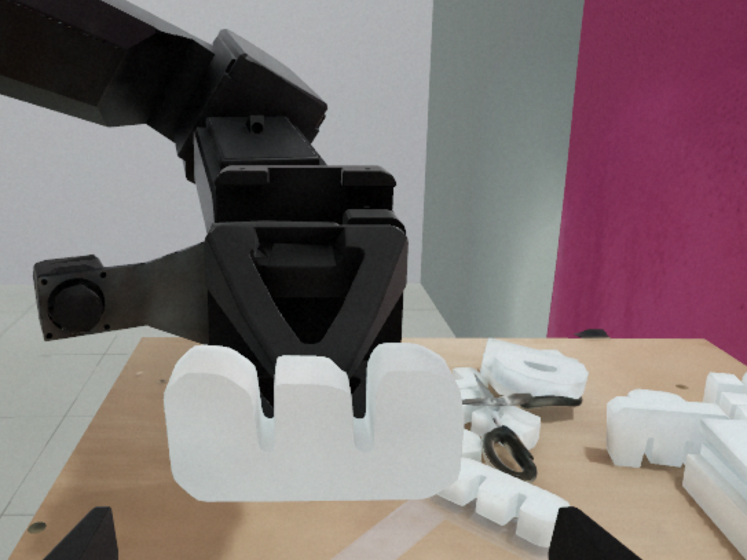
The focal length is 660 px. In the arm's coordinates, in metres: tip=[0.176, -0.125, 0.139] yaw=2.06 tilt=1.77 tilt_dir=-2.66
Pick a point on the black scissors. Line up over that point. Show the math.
Black scissors: pixel (504, 431)
Where the gripper would land: below the picture
Gap right in the picture ≈ 0.124 m
Gap up in the picture ≈ 0.263 m
Picture right, in the arm's axes = (cos(yaw), sin(yaw)) = (cos(2.06), sin(2.06)) = (-0.470, 0.883)
Picture up, in the arm's axes = (-sin(yaw), cos(yaw)) = (-0.883, -0.470)
Move = gap right × picture right + gap up × picture up = 0.124 × (-0.470, 0.883) + 0.263 × (-0.883, -0.470) = (-0.291, -0.014) m
Goal = tip + move = (0.176, -0.125) + (-0.291, -0.014) = (-0.115, -0.139) m
Distance to move = √((-0.291)² + (-0.014)²) = 0.291 m
Lined up before moving (within 0.02 m)? 0.291 ≥ 0.02, so no
